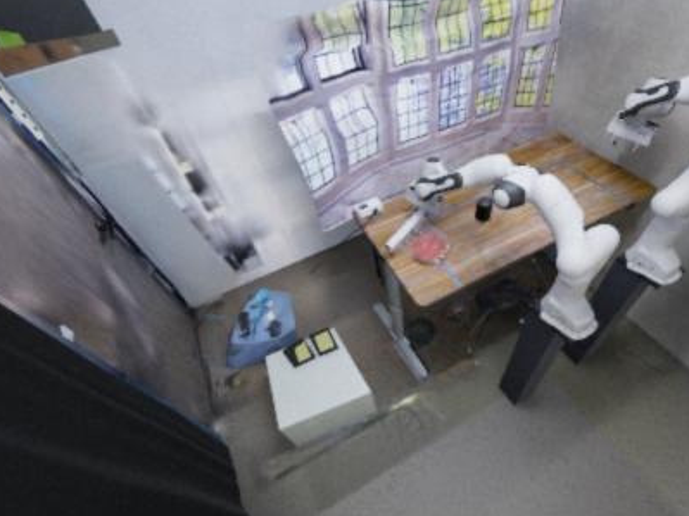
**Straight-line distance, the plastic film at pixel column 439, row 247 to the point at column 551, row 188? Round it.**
approx. 0.6 meters

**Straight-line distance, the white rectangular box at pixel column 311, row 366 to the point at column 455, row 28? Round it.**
approx. 1.8 meters

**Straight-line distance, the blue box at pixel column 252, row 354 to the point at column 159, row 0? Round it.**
approx. 1.8 meters

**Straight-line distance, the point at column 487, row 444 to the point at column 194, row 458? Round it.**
approx. 1.5 meters

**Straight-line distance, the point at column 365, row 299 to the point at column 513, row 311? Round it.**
approx. 1.1 meters

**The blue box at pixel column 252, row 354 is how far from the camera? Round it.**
approx. 2.3 meters

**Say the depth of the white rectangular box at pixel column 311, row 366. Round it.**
approx. 2.0 meters

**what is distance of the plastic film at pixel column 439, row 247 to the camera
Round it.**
approx. 1.6 meters

